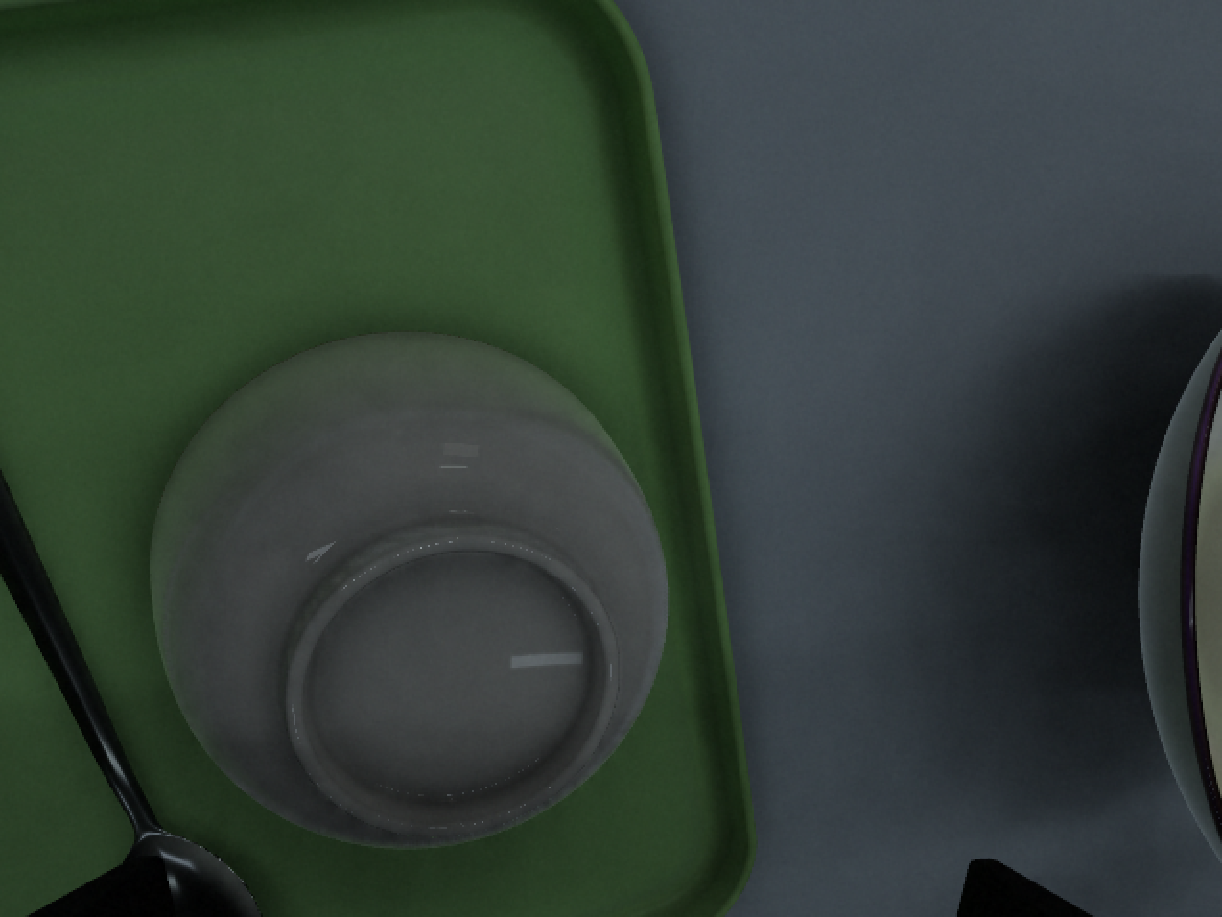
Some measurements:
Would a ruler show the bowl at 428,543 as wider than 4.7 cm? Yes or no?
yes

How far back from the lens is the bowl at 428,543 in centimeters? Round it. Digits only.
14

